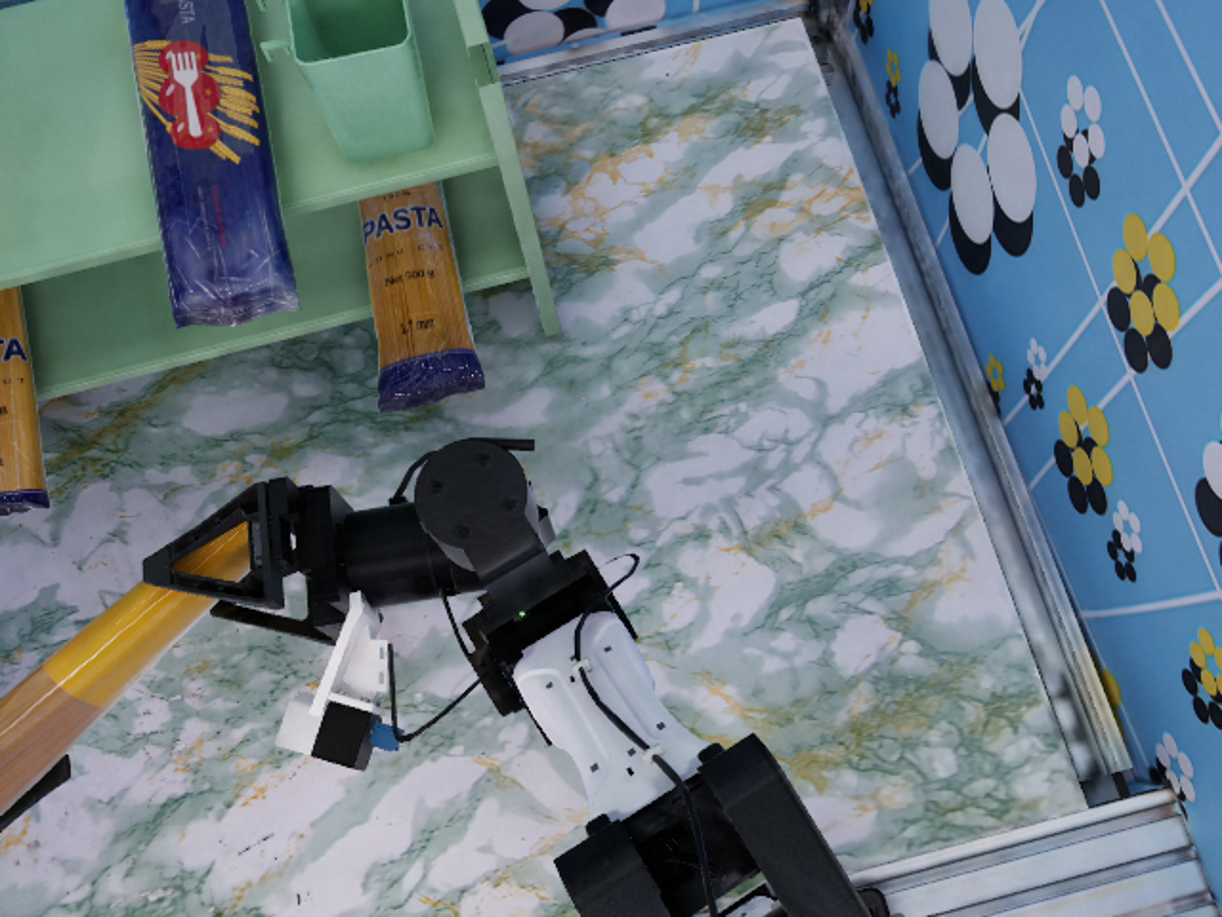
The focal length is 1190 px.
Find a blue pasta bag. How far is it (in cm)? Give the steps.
Location: (214, 193)
Edge pixels: (149, 168), (272, 147)
Apparent size = √((272 − 149)² + (168 − 147)²) = 125 px
Physical size ≈ 7.0 cm
Distance from the camera = focal length × physical size / apparent size = 1190 × 7.0 / 125 = 66.6 cm
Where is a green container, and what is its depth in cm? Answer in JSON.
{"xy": [371, 69], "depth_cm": 62.8}
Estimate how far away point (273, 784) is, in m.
0.87
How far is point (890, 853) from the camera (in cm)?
83.9
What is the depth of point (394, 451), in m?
0.95
